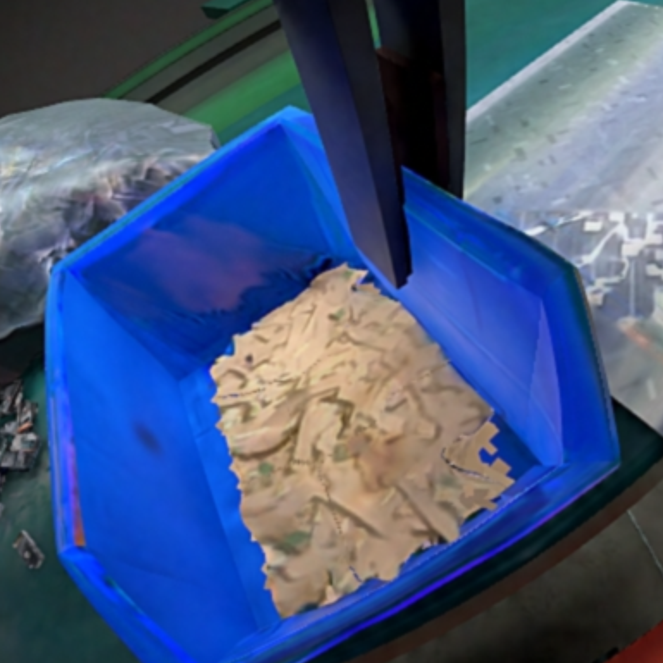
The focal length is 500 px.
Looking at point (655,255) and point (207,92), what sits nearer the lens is point (655,255).
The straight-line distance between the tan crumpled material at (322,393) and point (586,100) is 180 mm.
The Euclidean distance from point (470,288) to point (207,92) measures 519 mm.
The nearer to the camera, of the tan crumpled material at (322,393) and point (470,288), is point (470,288).
